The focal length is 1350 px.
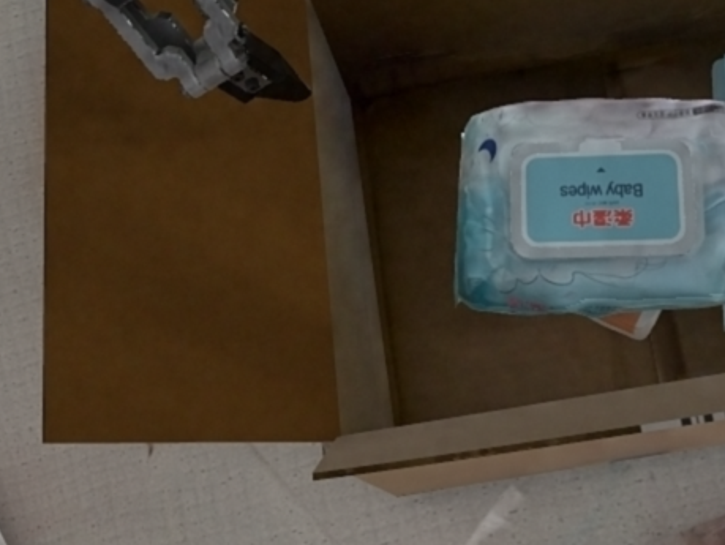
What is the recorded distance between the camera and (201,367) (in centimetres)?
55.8

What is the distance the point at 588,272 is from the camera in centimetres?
68.3

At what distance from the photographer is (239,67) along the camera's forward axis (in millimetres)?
470

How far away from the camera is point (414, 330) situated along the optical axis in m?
0.770

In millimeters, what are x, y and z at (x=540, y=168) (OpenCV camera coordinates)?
(93, -54, 697)

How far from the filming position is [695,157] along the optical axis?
2.258 feet

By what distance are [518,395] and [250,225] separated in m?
0.228

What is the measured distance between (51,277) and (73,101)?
0.249ft

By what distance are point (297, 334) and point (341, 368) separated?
50 mm

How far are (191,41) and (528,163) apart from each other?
26.1 cm

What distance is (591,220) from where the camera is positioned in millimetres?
685

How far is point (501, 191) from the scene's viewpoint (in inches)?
27.59

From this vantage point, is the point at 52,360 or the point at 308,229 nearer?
the point at 52,360

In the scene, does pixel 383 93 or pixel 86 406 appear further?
pixel 383 93

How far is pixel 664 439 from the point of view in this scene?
0.667m

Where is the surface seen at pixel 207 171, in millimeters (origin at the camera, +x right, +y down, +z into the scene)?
(-66, -44, 583)

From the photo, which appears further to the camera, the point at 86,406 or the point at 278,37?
the point at 278,37
